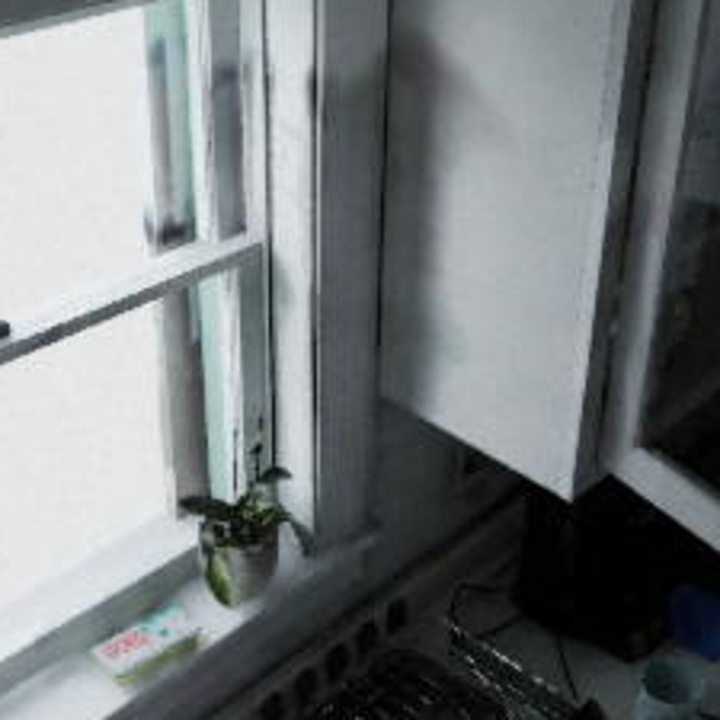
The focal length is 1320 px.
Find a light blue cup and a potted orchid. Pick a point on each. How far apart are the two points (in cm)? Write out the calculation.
Light blue cup: at (660, 683), depth ≈ 183.9 cm
Potted orchid: at (235, 561), depth ≈ 163.7 cm
Difference in the image plane ≈ 58.2 cm
Depth difference = 183.9 − 163.7 = 20.2 cm
Distance = √(difference in the image plane² + depth difference²) = √(58.2² + 20.2²) = 61.6 cm
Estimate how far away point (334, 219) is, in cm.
151.9
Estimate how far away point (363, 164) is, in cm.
151.9
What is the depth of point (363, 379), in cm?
169.6
